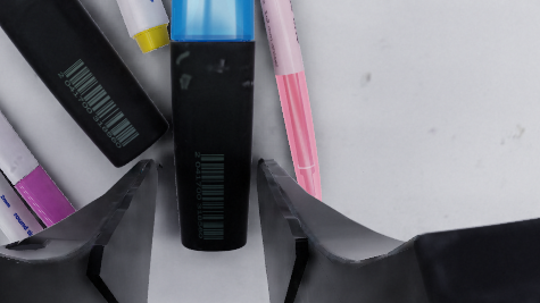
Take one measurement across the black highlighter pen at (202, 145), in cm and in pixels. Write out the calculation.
True size: about 2.6 cm
Edge pixels: (172, 145), (252, 145)
Apparent size = 252 - 172 = 80 px
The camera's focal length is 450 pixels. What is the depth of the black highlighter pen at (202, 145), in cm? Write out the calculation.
Distance from the camera = focal length * true size / apparent size = 450 * 2.6 / 80 = 14.6 cm
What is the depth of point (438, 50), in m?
0.158
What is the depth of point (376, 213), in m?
0.170
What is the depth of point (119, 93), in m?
0.143
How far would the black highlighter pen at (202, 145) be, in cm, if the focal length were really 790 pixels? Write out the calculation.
Distance from the camera = focal length * true size / apparent size = 790 * 2.6 / 80 = 25.7 cm
